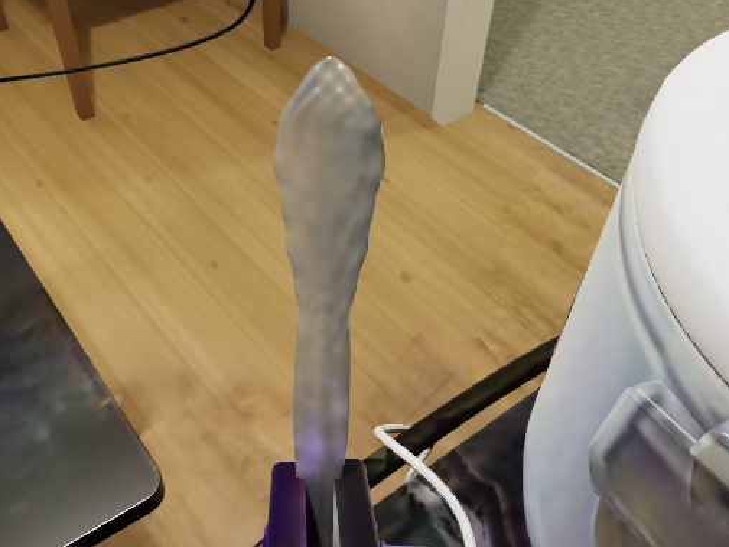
Find the real distance, not the image one, between the spot at pixel (246, 344) and the spot at pixel (533, 321).
A) 3.7 feet
B) 9.9 feet
C) 6.1 feet
D) 2.2 feet
D) 2.2 feet

Looking at this photo, what's the depth of the spot at pixel (182, 286)?
A) 9.6 feet
B) 15.6 feet
C) 5.9 feet
D) 3.6 feet
C) 5.9 feet

does the spot at pixel (684, 269) exceed 0.6 feet in distance from the camera
A) No
B) Yes
B) Yes

